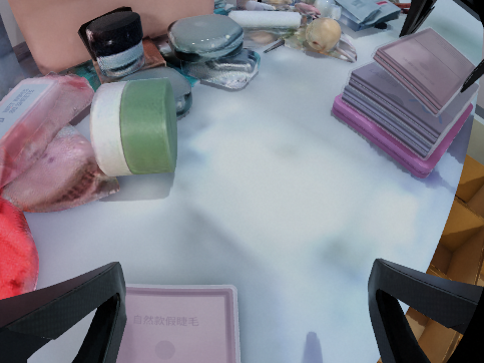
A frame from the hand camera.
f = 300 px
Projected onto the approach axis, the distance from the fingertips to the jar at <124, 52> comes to 19.7 cm.
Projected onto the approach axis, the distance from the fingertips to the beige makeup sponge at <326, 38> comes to 26.4 cm.
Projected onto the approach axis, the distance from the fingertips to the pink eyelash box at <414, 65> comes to 13.4 cm.
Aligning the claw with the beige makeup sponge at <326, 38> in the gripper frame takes 10.8 cm right and 11.9 cm up.
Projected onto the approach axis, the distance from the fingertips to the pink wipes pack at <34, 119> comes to 13.1 cm.
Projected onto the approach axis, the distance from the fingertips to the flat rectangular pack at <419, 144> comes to 11.7 cm.
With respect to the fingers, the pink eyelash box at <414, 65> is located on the right.
